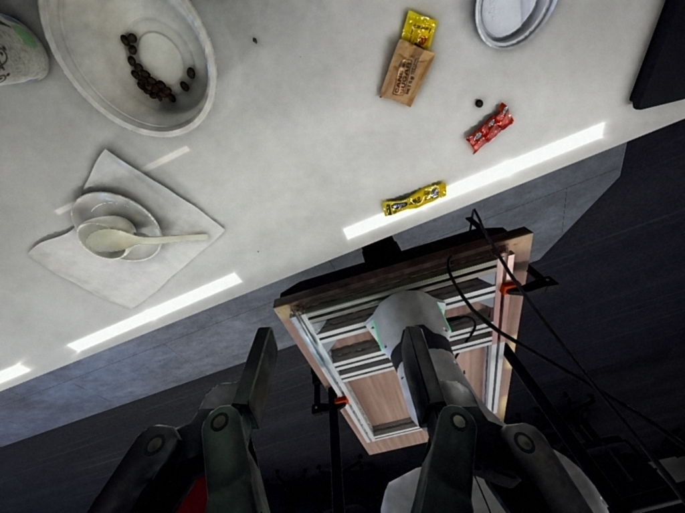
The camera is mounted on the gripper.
**The white bowl at [174, 31] or the cream spoon at [102, 239]: which one is nearer the camera? Return JSON.**
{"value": "white bowl"}

**Need depth of the red sauce packet at [496, 124] from the camera. Measure in centimeters. Return JSON.**
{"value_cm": 36.7}

**Which is the more distant of the yellow sauce packet at [423, 194] and the brown sugar packet at [406, 89]? Return JSON.**
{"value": "yellow sauce packet"}

**Distance of the small yellow packet at [421, 31] from the lens in centimeters? Return JSON.**
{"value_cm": 30.0}

